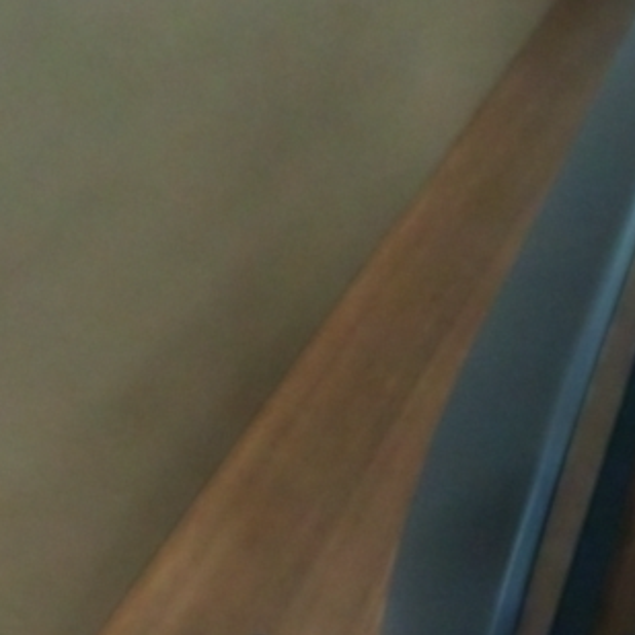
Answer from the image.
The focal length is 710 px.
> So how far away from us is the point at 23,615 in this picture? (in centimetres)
approximately 40.1 cm
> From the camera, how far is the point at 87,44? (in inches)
approximately 13.6 in
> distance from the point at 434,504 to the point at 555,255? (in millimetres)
approximately 36 mm
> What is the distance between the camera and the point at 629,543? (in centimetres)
approximately 34.6 cm
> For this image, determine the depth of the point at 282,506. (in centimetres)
approximately 44.1 cm
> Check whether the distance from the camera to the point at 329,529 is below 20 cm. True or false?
false
